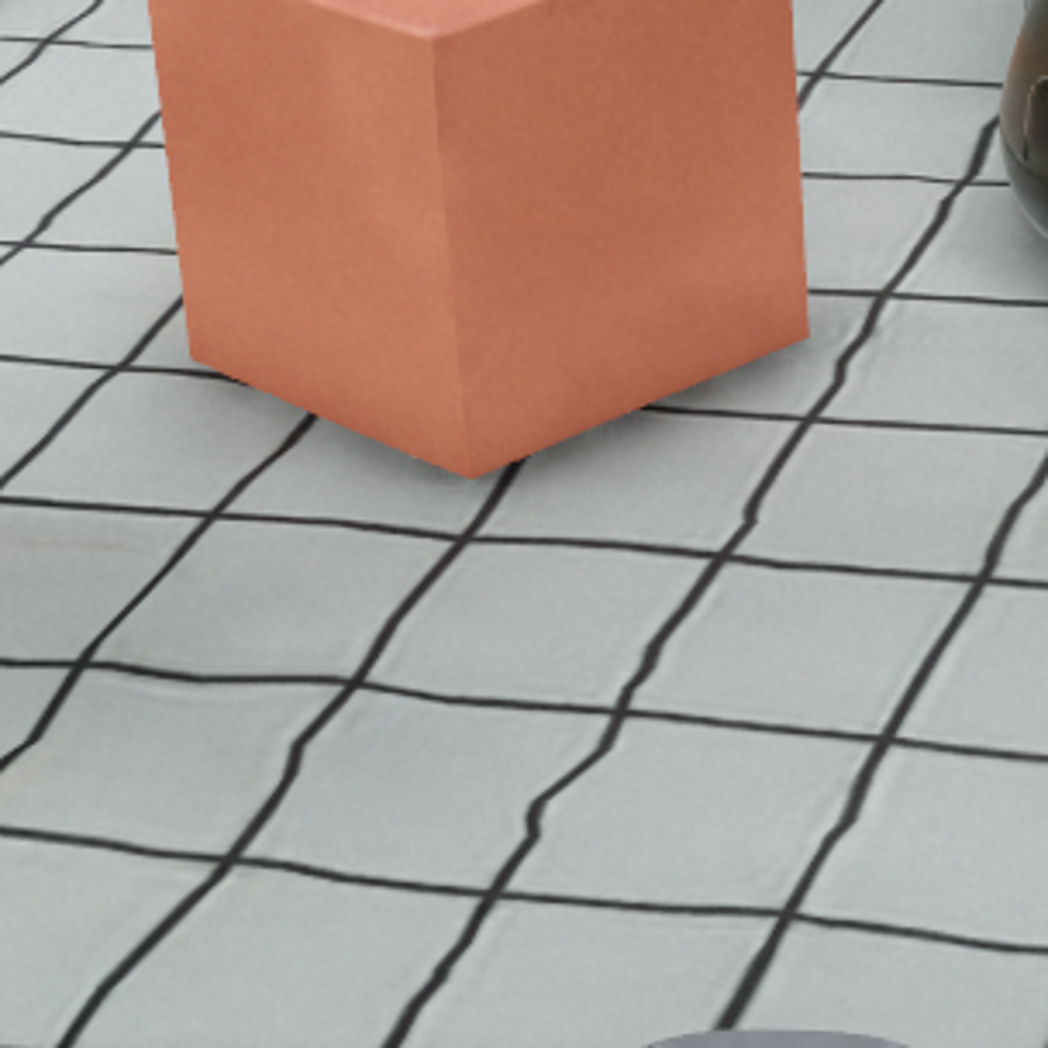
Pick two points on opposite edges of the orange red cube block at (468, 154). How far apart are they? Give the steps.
Real size: about 9.6 cm
Opposite edges: (169, 191), (799, 114)
Size in the image = sqrt((799 - 169)^2 + (191 - 114)^2) = 635 px
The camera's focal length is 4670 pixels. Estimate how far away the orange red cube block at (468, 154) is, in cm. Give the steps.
Depth = focal length * real size / size in the image = 4670 * 9.6 / 635 = 70.6 cm
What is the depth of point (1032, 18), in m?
0.765
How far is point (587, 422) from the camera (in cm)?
69.0
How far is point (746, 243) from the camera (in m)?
0.701
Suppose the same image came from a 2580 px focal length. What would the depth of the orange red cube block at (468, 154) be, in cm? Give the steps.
Depth = focal length * real size / size in the image = 2580 * 9.6 / 635 = 39.0 cm
